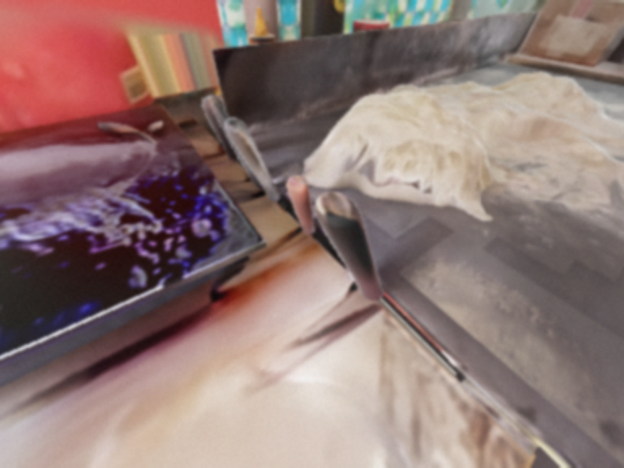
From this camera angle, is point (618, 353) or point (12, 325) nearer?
point (12, 325)

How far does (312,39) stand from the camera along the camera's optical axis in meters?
0.413

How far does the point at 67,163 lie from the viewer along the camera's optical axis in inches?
11.24

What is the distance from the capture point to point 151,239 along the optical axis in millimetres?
207

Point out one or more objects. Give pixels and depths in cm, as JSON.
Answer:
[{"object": "reddish-pink handled knife", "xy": [294, 182], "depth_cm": 21.4}, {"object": "red rimmed jar", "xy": [371, 26], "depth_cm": 47.8}, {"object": "dark cooktop", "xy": [69, 273], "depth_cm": 18.2}, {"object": "brown handled knife", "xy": [358, 257], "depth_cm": 17.6}]

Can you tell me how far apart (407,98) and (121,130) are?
0.393 meters

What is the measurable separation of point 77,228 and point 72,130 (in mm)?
229

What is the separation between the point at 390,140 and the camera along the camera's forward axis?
306 millimetres

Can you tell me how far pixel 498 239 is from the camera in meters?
0.275

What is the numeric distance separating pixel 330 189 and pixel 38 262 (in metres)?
0.288

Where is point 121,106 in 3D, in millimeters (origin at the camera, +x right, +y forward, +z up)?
(-343, 444, 230)

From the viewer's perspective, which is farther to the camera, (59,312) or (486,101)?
(486,101)

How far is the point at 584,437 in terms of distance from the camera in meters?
0.158

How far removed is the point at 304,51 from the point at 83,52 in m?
0.343

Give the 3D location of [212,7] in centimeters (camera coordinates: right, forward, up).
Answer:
(-17.7, 43.8, 40.2)

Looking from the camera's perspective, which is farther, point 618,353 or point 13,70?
point 13,70

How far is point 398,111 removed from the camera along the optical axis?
0.313 meters

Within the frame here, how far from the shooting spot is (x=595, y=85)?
2.209ft
